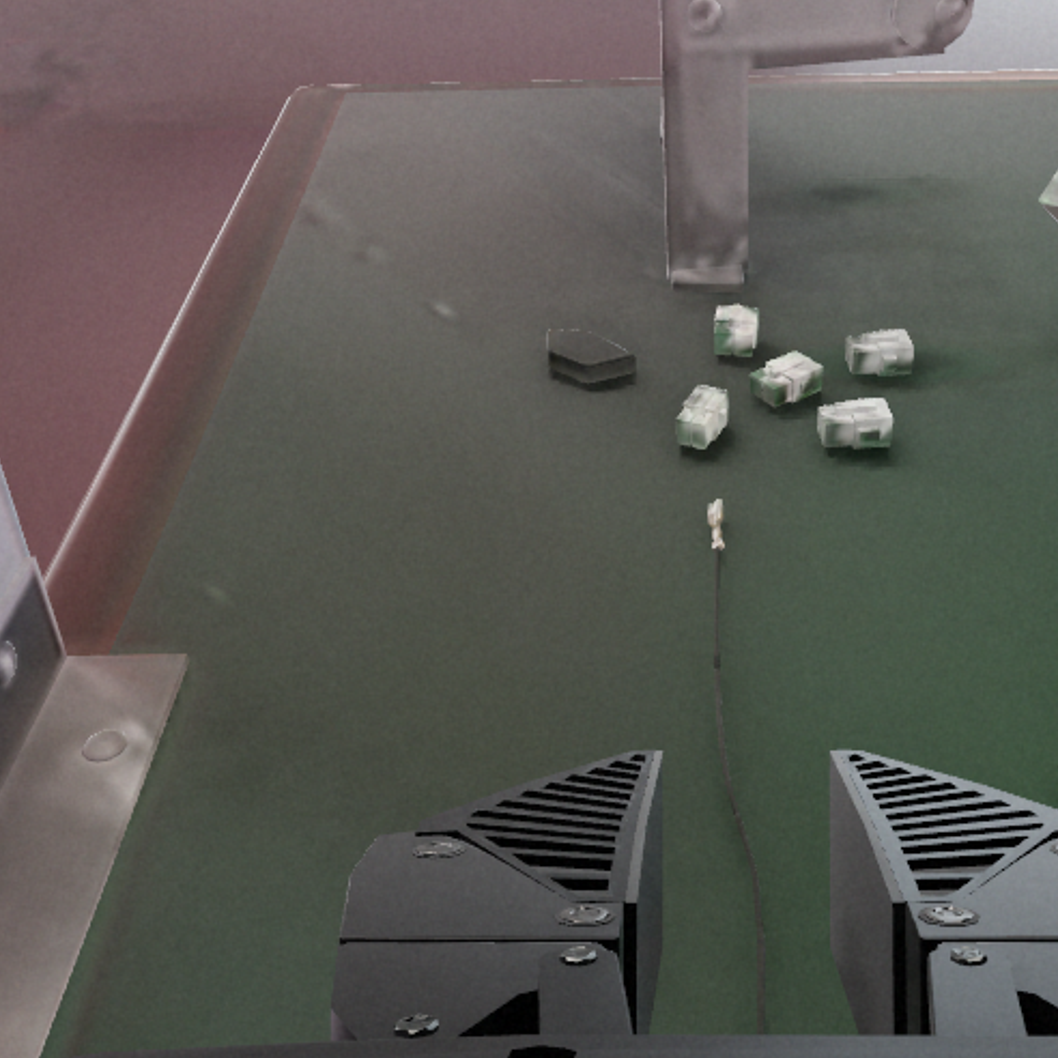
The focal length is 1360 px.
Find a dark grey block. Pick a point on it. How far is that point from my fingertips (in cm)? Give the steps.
Where the fingertips would meet: pixel (746, 850), depth ≈ 18.9 cm
Dark grey block: pixel (581, 351), depth ≈ 41.0 cm
Forward = object depth - fingertip depth = 41.0 - 18.9 = 22.1 cm
Right of the fingertips ≈ -4.4 cm
Down from the fingertips ≈ -7.7 cm
Total distance = √(forward² + right² + down²) = √(22.1² + (-4.4)² + (-7.7)²) = 23.8 cm
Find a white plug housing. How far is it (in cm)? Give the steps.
Pixel: (839, 429)
Opposite edges: (817, 427), (891, 421)
Size in the image = √((891 - 817)² + (427 - 421)²) = 74 px
Real size ≈ 2.1 cm
Distance = focal length · real size / size in the image = 1360 · 2.1 / 74 = 38.6 cm
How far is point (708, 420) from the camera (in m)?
0.374
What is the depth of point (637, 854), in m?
0.141
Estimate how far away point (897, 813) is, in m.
0.157
